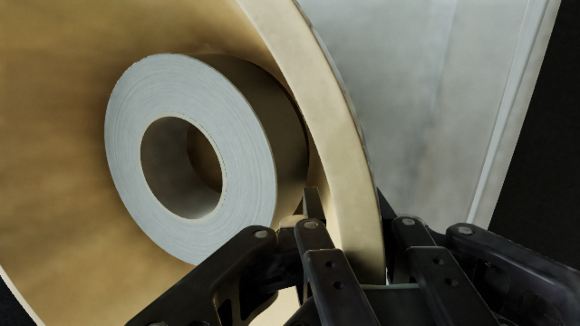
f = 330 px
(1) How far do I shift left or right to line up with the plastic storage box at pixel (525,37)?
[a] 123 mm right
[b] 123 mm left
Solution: a
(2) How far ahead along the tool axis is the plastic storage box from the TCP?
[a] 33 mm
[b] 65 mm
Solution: b
